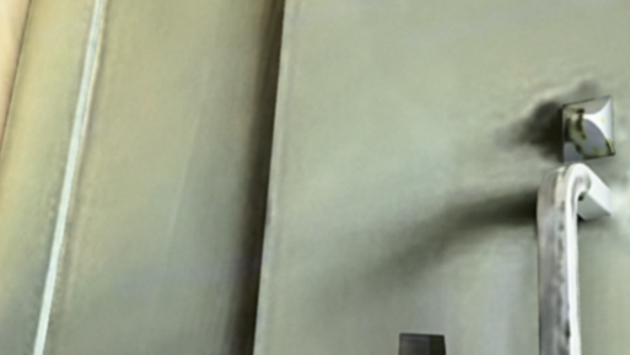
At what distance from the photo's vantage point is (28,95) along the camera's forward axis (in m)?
0.38

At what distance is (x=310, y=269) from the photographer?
0.27 metres

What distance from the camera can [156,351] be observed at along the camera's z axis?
296 mm

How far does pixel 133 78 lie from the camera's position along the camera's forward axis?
1.150 ft

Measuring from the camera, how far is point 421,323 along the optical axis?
242mm

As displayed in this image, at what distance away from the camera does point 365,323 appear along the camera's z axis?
0.821 ft

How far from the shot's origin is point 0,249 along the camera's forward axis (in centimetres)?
35.2
